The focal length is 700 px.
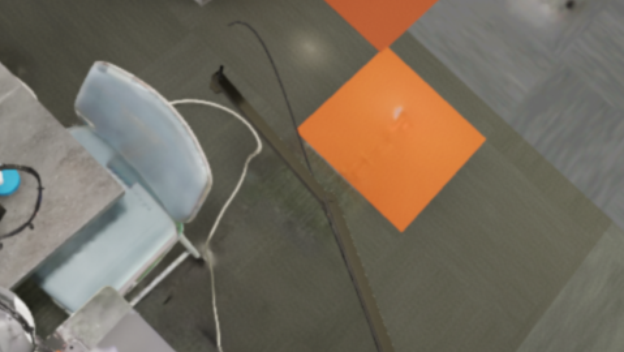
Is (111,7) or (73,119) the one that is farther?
(111,7)

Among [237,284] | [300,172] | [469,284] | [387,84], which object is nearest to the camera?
[300,172]

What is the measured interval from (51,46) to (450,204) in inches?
69.34

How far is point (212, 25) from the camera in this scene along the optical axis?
2985 mm

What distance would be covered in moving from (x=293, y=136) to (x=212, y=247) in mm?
578

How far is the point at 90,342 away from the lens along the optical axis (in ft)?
5.149

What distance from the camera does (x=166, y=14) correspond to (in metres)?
2.953

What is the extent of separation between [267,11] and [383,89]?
61.5 centimetres

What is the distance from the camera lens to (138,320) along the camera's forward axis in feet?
5.272

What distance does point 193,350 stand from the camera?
2.540 meters

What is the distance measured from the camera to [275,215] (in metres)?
2.772

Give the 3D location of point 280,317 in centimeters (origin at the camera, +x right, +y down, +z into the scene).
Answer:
(-11.9, 53.7, 264.7)

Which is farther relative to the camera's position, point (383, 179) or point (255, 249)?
point (383, 179)

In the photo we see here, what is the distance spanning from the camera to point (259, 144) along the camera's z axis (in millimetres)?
2846

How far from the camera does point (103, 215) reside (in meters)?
2.001

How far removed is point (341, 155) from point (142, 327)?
4.843 feet

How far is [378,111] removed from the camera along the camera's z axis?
302.1cm

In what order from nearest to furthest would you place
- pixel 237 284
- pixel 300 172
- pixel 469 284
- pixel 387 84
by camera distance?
pixel 300 172 → pixel 237 284 → pixel 469 284 → pixel 387 84

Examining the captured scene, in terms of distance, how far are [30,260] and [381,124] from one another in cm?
174.1

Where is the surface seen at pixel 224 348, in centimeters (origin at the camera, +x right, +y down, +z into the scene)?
(-32.1, 63.6, 256.5)

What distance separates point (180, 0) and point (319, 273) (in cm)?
130.6

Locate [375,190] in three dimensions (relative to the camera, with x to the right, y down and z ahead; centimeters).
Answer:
(26.5, 6.2, 289.8)

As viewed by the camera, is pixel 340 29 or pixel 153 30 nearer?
pixel 153 30
